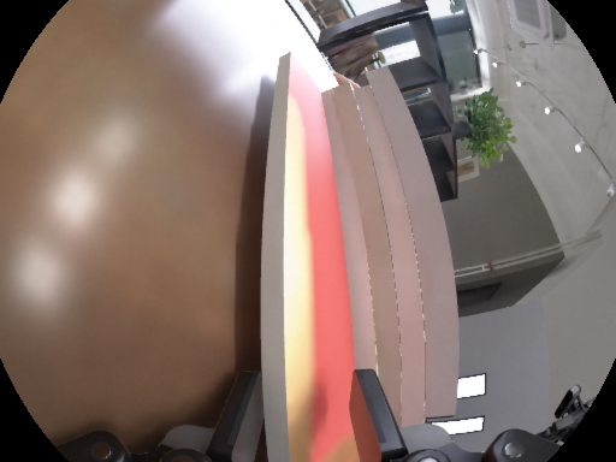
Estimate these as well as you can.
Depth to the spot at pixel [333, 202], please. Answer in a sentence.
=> From the lens, the spot at pixel [333, 202] is about 12.0 cm away.
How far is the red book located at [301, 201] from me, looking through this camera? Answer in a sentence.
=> The distance from the camera to the red book located at [301, 201] is 8.9 cm.
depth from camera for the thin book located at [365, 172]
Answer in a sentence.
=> The depth of the thin book located at [365, 172] is 11.9 cm.
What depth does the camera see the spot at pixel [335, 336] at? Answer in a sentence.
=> Measured from the camera, the spot at pixel [335, 336] is 9.1 cm away.
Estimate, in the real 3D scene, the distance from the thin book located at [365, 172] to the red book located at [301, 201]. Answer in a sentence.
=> Between the thin book located at [365, 172] and the red book located at [301, 201], the distance is 5.0 cm.
